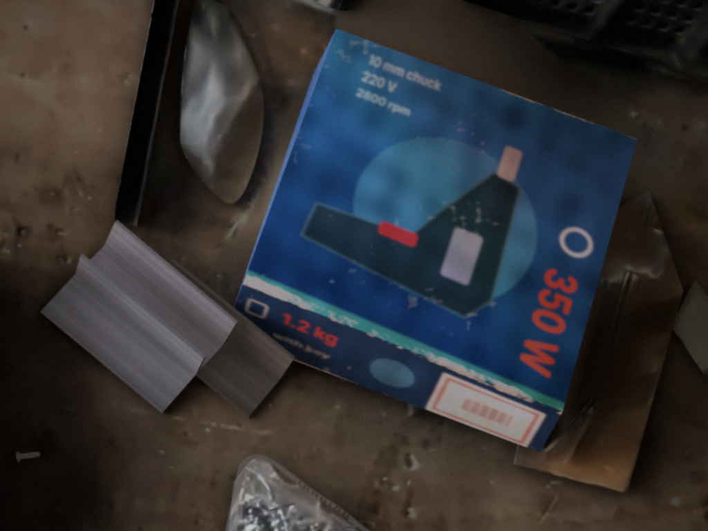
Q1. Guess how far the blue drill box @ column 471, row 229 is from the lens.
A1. about 4.6 feet

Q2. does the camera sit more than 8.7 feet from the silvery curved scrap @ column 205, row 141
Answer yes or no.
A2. no

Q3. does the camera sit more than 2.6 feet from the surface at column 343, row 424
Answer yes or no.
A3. yes

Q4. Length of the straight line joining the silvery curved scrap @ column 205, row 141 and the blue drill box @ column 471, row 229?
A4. about 0.6 feet

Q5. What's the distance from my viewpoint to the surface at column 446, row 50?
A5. about 5.0 feet

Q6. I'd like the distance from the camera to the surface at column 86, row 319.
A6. about 4.4 feet

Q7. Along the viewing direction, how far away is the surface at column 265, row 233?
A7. about 4.5 feet

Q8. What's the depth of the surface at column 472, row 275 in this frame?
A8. about 4.6 feet

